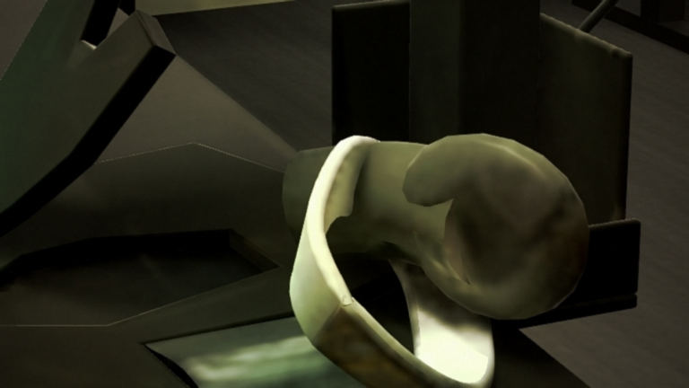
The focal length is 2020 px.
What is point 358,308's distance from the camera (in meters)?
0.39

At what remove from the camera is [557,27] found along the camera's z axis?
1.671ft

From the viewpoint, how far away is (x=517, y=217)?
44.1cm

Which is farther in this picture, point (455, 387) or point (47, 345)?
point (47, 345)

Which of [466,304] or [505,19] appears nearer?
[466,304]

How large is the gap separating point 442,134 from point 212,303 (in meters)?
0.09

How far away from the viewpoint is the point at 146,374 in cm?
43.6

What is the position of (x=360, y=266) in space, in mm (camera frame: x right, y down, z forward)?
(4, 18, 497)

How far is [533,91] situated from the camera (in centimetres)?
52.1

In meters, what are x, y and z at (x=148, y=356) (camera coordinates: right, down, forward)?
(-0.043, 0.036, 0.445)

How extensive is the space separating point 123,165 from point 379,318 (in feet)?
0.40

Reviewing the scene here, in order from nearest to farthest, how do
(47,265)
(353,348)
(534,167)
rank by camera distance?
(353,348) → (534,167) → (47,265)

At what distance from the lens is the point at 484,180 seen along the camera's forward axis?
44.4 centimetres

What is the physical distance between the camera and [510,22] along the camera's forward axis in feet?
1.68

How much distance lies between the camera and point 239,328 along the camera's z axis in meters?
0.46

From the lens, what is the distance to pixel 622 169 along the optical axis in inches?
19.33

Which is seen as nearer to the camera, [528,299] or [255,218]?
[528,299]

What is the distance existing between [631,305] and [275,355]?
0.10 m

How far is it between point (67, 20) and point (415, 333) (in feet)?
0.41

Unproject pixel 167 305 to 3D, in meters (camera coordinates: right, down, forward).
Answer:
(-0.041, 0.026, 0.473)

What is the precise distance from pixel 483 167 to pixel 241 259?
9.4cm

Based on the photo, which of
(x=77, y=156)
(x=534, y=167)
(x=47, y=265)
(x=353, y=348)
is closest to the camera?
(x=353, y=348)

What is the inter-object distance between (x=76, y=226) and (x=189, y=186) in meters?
0.04
